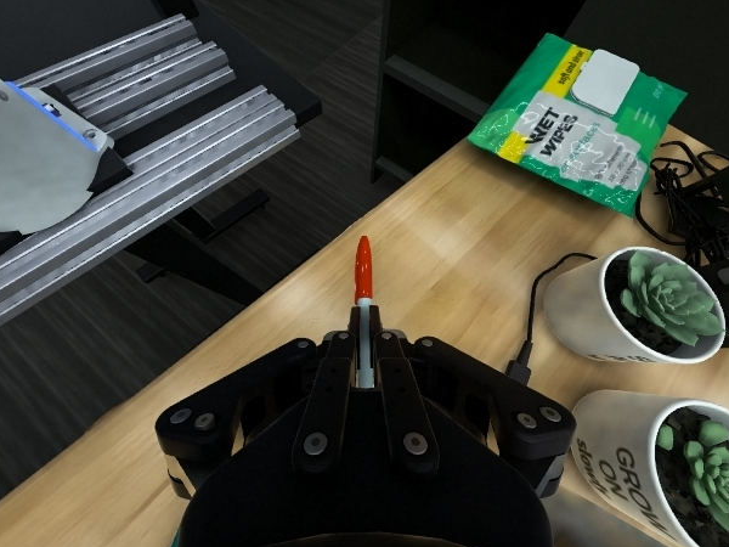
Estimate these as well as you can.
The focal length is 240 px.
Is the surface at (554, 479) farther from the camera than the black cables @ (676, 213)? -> no
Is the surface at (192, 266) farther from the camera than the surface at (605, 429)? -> yes
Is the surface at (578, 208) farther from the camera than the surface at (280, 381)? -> yes
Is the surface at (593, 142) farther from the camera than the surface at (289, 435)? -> yes
